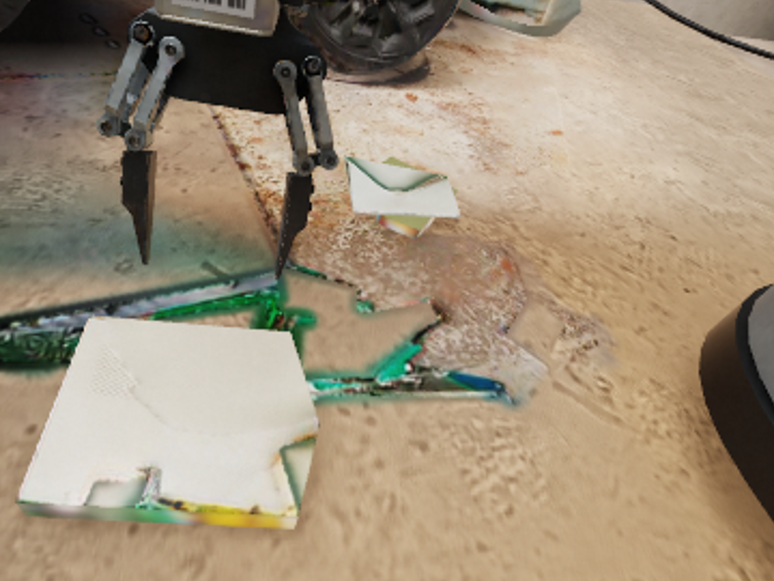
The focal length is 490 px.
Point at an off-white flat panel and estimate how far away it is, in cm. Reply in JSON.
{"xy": [254, 418], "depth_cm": 32.4}
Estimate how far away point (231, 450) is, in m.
0.306
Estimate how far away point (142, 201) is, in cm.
24.7
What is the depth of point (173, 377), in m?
0.334
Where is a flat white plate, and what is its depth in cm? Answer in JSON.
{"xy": [426, 194], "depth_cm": 54.7}
